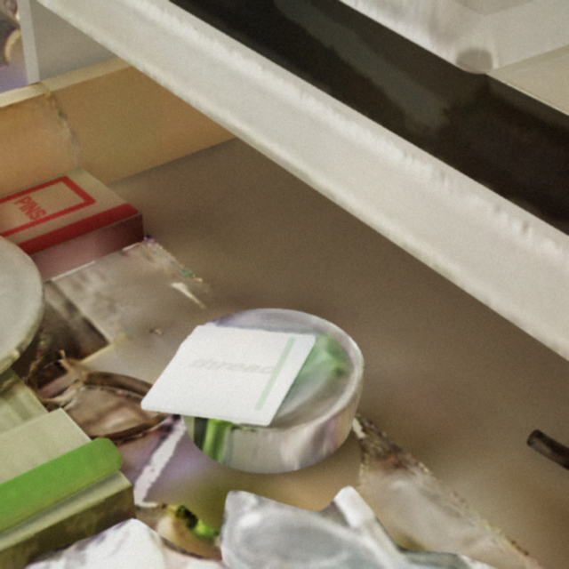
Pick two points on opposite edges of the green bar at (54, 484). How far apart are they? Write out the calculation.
Actual size ≈ 1.6 cm
Edge pixels: (43, 463), (63, 500)
Size in pixels = sqrt((63 - 43)^2 + (500 - 463)^2) = 42 px
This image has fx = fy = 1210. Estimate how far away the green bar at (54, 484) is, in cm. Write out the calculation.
Distance = focal length * actual size / size in pixels = 1210 * 1.6 / 42 = 46.1 cm
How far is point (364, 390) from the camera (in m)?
0.527
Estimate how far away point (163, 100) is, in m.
0.662
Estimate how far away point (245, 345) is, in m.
0.508
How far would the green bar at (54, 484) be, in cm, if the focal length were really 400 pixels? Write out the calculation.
Distance = focal length * actual size / size in pixels = 400 * 1.6 / 42 = 15.2 cm
